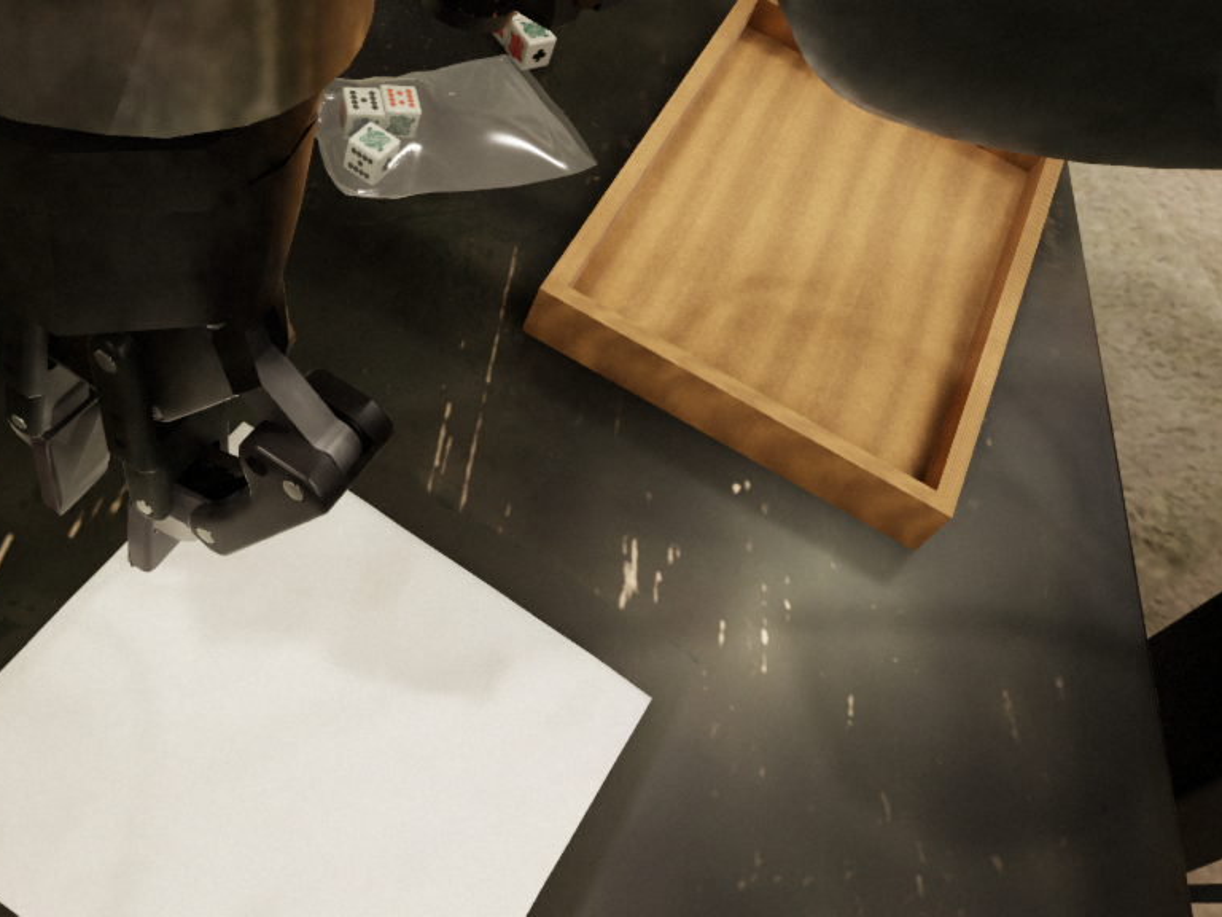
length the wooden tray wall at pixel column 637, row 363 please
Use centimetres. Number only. 17.0
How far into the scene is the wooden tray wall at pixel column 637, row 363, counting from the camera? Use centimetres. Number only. 46.2
